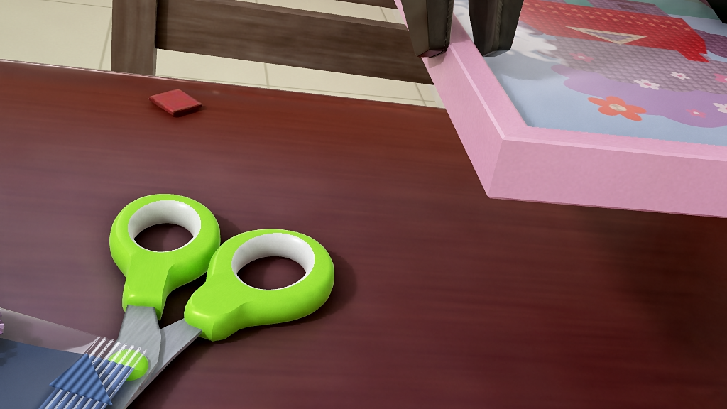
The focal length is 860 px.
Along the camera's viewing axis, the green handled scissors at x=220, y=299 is 9 in out.
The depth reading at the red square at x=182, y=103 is 13 in.
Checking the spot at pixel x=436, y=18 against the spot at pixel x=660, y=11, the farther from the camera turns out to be the spot at pixel x=660, y=11.
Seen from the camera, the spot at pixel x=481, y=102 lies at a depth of 7 in.
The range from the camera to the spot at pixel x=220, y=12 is 33 in.
